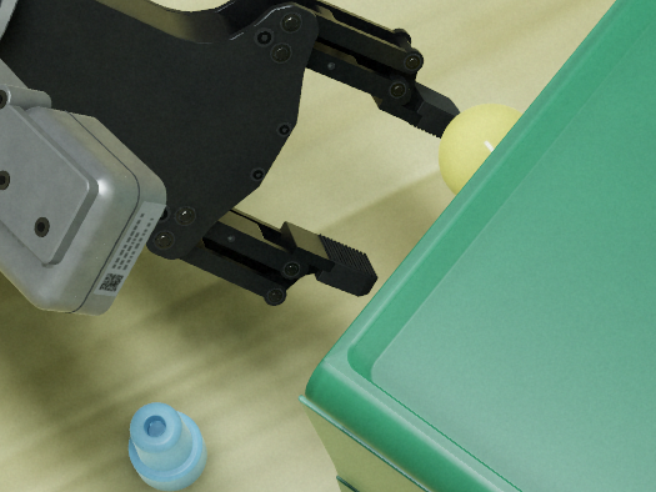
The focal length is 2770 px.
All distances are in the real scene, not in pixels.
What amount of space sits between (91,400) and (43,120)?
12.00 inches

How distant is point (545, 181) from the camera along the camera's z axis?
0.771 m

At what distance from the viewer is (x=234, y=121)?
0.834 metres

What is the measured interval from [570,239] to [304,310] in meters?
0.257

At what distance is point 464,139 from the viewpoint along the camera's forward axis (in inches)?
31.60

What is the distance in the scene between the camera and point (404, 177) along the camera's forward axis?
3.358 feet

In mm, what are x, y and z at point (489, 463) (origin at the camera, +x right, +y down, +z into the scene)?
(43, 58, 744)

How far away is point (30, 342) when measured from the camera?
3.330 ft

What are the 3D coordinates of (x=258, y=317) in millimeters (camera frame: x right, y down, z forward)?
(-25, 26, 1010)

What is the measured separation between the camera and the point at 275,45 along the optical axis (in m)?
0.826

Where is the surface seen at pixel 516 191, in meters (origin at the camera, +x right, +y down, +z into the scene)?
(0.052, -0.015, 0.771)

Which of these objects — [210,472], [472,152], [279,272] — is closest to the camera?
[472,152]

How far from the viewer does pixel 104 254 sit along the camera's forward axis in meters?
0.708

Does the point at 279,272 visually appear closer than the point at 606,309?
No

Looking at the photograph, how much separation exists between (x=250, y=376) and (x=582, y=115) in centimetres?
26.0

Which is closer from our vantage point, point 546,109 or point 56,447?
point 546,109

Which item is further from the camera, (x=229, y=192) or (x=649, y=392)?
(x=229, y=192)

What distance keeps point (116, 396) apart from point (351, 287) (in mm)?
161

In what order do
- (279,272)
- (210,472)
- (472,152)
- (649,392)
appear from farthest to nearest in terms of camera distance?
1. (210,472)
2. (279,272)
3. (472,152)
4. (649,392)

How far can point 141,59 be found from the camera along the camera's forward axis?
0.818 m

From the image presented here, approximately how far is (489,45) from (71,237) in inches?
14.51

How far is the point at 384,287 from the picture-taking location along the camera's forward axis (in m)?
0.761

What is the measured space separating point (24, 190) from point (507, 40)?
1.202ft
